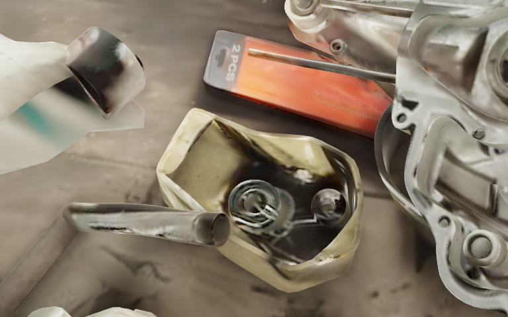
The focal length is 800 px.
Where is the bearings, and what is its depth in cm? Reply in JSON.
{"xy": [241, 218], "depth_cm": 67.3}
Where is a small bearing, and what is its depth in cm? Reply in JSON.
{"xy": [319, 203], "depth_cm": 67.8}
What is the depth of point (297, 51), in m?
0.771
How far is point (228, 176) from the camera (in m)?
0.705
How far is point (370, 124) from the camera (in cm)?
72.8
